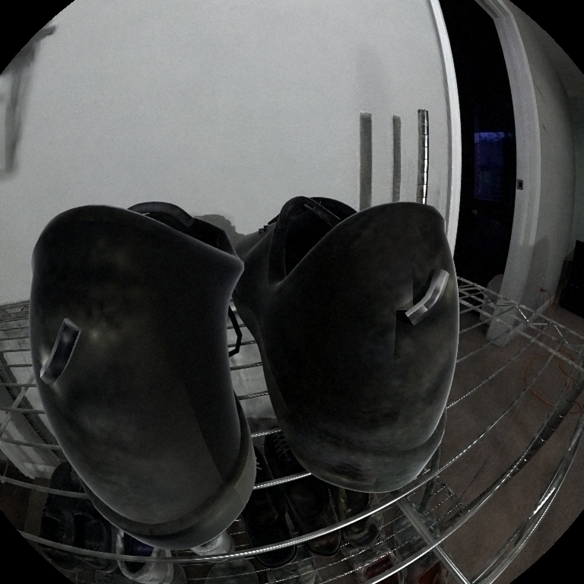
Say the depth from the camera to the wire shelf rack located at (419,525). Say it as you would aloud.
Sixty-two millimetres.
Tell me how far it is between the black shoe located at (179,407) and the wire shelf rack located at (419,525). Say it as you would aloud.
One hundred six millimetres.
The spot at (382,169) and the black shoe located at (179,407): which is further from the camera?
The spot at (382,169).
